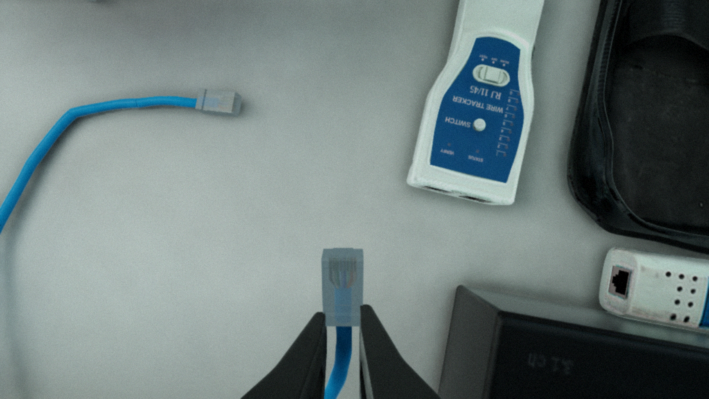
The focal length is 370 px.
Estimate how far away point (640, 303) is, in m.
0.19
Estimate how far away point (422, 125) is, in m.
0.20
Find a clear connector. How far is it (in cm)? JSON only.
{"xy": [344, 305], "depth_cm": 10.7}
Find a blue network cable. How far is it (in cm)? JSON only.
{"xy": [33, 163], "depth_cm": 19.9}
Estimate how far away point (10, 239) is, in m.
0.20
